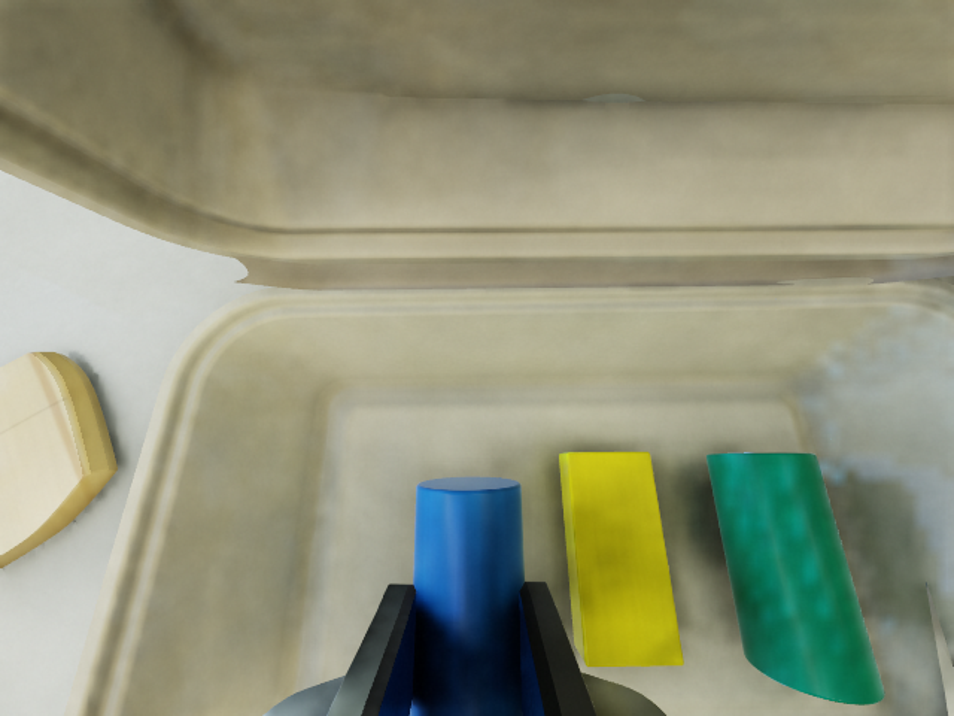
Operator: Does the end effector need a leftward or rightward shift to align with the yellow slab?
Robot: right
Operator: Which way should the end effector shift to line up with the green toy block, left or right?
Robot: right
Operator: In the image seen by the wrist camera, must the arm shift upward or downward to aim at the green toy block?
Robot: up
Operator: What's the approach-axis offset to the yellow slab from the fingertips, in centimetres?
Robot: roughly 1.8 centimetres
Operator: i need the depth for the green toy block
Report lengths in centimetres.
Robot: roughly 9.0 centimetres
Operator: I'm the arm. In my wrist camera, how far is the yellow slab above or below where I'm pointing, in centimetres?
Robot: up: 0.2 centimetres
